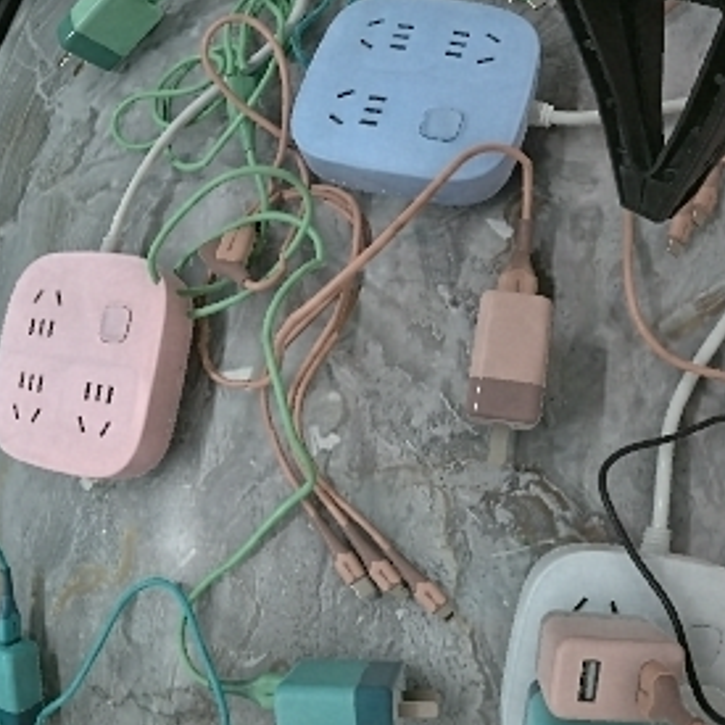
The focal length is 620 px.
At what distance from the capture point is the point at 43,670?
0.27 metres

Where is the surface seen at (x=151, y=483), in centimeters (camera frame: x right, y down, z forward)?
(-9.9, 5.3, 27.2)

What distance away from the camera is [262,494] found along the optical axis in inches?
10.22

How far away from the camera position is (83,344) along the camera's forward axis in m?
0.26

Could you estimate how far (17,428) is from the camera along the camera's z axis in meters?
0.26

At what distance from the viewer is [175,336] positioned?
0.26 m

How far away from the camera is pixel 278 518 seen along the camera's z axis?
0.819 ft

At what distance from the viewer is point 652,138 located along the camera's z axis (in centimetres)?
14.4

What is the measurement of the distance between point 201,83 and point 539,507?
27.2cm

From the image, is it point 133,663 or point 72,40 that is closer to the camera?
point 133,663

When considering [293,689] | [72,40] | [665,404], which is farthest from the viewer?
[72,40]

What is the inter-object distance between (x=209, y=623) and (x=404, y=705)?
0.10m

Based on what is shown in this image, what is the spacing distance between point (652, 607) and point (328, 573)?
132 millimetres

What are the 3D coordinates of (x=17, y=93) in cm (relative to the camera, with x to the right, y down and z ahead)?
(-23.0, -18.0, 34.0)

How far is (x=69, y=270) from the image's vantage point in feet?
0.87

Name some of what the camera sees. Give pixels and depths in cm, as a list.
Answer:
- blue power strip [409, 112]: 24.5 cm
- pink power strip [75, 380]: 25.6 cm
- green plug [93, 35]: 28.9 cm
- orange charging cable [304, 378]: 26.1 cm
- salmon pink plug [507, 349]: 20.8 cm

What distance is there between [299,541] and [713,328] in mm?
200

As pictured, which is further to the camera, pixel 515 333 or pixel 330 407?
pixel 330 407
